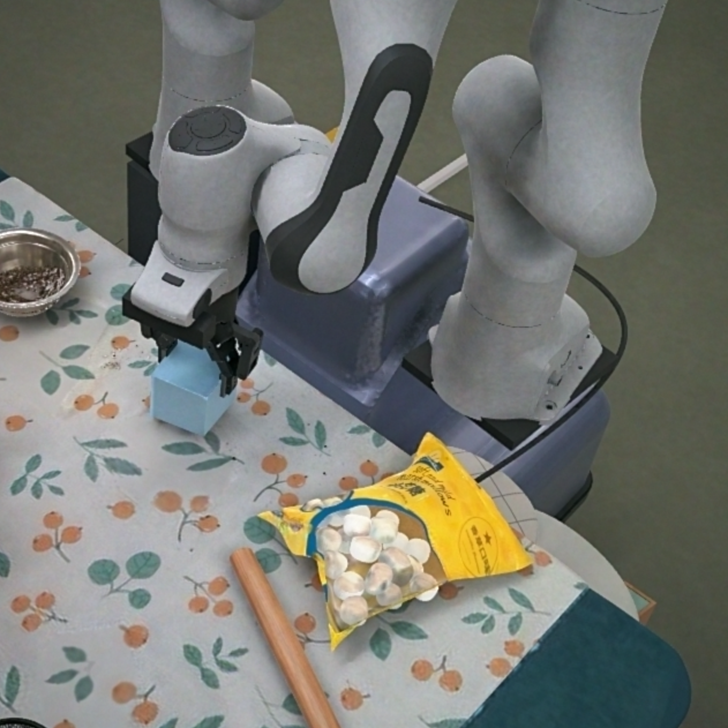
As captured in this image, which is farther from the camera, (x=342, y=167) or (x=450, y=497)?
(x=450, y=497)

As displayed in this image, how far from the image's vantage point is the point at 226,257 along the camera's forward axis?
4.291 feet

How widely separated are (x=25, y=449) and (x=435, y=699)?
51.0cm

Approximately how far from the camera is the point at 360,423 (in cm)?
154.8

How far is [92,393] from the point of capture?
60.22 inches

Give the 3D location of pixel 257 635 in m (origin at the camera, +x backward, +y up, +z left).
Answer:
(-1.347, -0.267, 0.104)

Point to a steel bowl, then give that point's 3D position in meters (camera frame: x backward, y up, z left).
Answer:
(12,246), at (-1.629, 0.140, 0.419)

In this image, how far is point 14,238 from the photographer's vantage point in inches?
64.08

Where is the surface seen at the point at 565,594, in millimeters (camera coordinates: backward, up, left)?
(-1424, -240, -210)

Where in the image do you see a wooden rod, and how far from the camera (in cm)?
[299,675], 129.3 cm

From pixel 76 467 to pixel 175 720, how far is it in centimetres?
31.5

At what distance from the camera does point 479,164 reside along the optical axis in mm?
1385

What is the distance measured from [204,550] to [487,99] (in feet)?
1.767

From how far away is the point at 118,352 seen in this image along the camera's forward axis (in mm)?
1576

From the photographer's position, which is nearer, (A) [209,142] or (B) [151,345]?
(A) [209,142]

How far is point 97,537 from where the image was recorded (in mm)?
1400

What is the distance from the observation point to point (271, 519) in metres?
1.399

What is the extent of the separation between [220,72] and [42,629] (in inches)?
27.58

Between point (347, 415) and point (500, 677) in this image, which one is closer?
point (500, 677)
